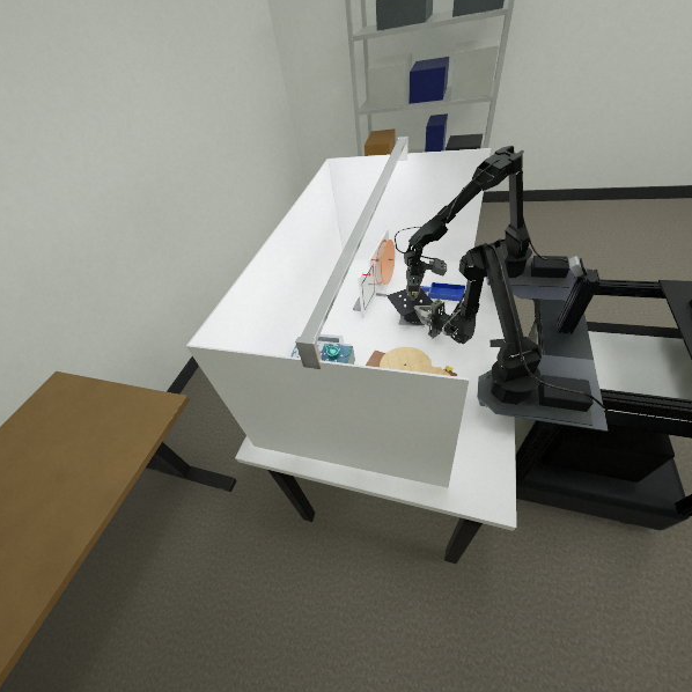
Input: I need to know which of the point at <396, 493> and the point at <389, 365> is farther from the camera.
Output: the point at <389, 365>
Input: Which one is deeper in the image, the point at <649, 444> or the point at <546, 461>?
Output: the point at <546, 461>
Input: How much distance separates the camera from the point at <406, 422>?
Output: approximately 0.749 m
Input: Quick one: depth of the point at <277, 238>?
Output: approximately 1.115 m
Input: how far away is the point at <573, 439> from the camera in this shot
Output: approximately 1.246 m
Input: What's the length of the vector from the point at <396, 493> to the point at <277, 238>?
Output: approximately 0.867 m
Input: distance the point at <546, 461> and the point at <573, 439>
Output: approximately 0.194 m
